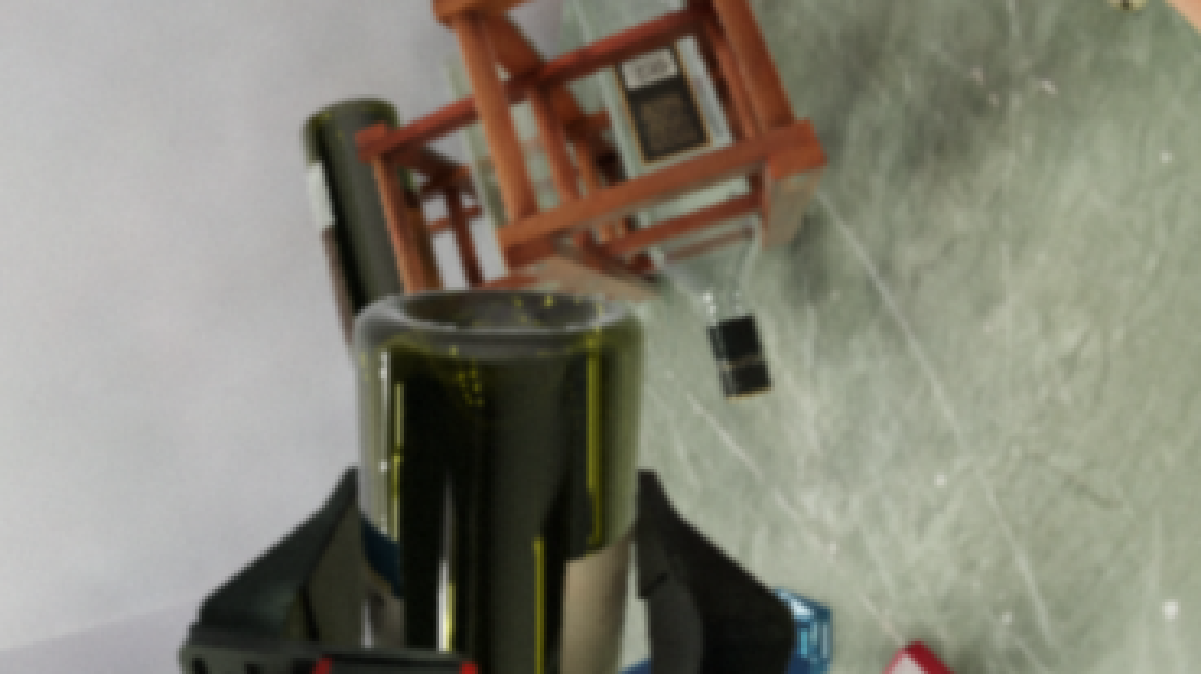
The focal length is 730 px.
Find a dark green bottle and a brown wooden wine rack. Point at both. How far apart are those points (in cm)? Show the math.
Dark green bottle: pixel (480, 532), depth ≈ 15.7 cm
Brown wooden wine rack: pixel (714, 17), depth ≈ 34.6 cm
Difference across the image ≈ 23.5 cm
Depth difference = 34.6 − 15.7 = 18.9 cm
Total distance = √(difference across the image² + depth difference²) = √(23.5² + 18.9²) = 30.2 cm
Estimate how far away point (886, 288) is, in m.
0.388
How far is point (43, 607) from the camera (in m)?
0.796
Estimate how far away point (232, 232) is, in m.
0.612
